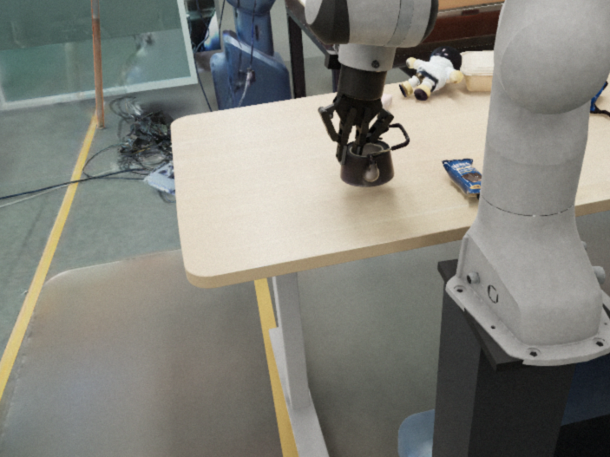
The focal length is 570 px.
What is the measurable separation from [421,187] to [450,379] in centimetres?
33.9

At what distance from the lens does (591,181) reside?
1013mm

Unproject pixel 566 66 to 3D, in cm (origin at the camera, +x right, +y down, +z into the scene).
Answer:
(22.9, -14.2, 50.3)

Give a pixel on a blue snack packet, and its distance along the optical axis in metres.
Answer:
(462, 177), 1.007 metres

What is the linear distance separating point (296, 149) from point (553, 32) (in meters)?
0.753

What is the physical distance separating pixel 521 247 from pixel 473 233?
0.233 feet

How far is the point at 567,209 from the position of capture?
0.677 m

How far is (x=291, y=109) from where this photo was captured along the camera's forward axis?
1.413 m

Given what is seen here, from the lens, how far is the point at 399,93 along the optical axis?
1.453m

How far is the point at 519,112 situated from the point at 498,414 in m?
0.434

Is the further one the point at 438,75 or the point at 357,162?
the point at 438,75

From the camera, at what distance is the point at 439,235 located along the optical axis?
92.0 centimetres

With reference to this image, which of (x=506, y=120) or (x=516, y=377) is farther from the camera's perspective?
(x=516, y=377)

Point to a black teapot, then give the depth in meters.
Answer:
(379, 153), 0.984 meters

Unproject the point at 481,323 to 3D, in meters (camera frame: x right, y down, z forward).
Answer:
(0.218, 0.118, 0.714)

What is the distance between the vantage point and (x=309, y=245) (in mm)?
909

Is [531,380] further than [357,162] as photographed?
No

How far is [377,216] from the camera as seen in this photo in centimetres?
96.8

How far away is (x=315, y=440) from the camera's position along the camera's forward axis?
1441 millimetres
